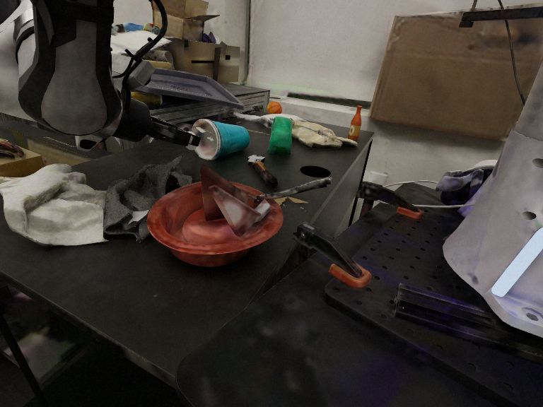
Depth-wise, which is further back, the reddish-brown triangular shard @ (226, 198) or the blue cup @ (230, 137)? Answer: blue cup
Depth-wise, which is further back, the adjustable wrench @ (258, 162) or the clamp @ (352, 273)? Answer: adjustable wrench
Depth-wise, which is further back, point (249, 367) or the white cloth @ (42, 201)? Answer: white cloth @ (42, 201)
Depth-wise, which is further back, the grey towel @ (126, 217) or point (59, 34)? Answer: grey towel @ (126, 217)
Depth-wise, which is further back, point (138, 393) or point (389, 261)? Answer: point (138, 393)
Depth-wise, which is further back, point (133, 246) or point (247, 153)? Answer: point (247, 153)
Estimate the camera's range to point (123, 229). (in centimeters) Answer: 41.5
